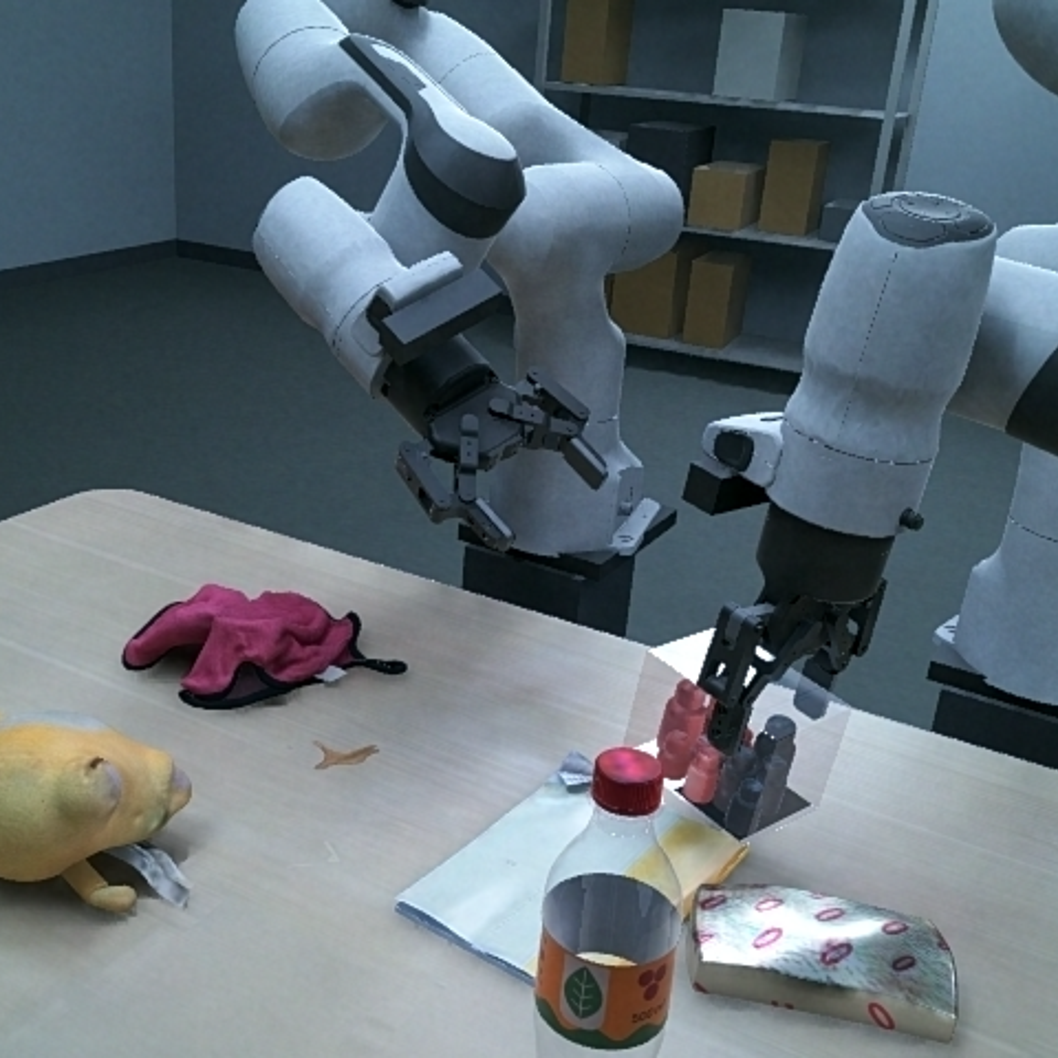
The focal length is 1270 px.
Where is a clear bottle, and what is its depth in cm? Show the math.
Pixel: (587, 895)
Edge pixels: (542, 920), (680, 933)
Size in pixels = sqrt((680 - 542)^2 + (933 - 920)^2) = 139 px
Real size ≈ 5.9 cm
Depth = focal length * real size / size in pixels = 1270 * 5.9 / 139 = 53.9 cm
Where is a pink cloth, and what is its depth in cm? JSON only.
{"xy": [250, 662], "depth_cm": 101.1}
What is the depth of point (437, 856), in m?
0.855
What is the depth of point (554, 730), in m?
1.016
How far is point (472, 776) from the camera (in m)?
0.946
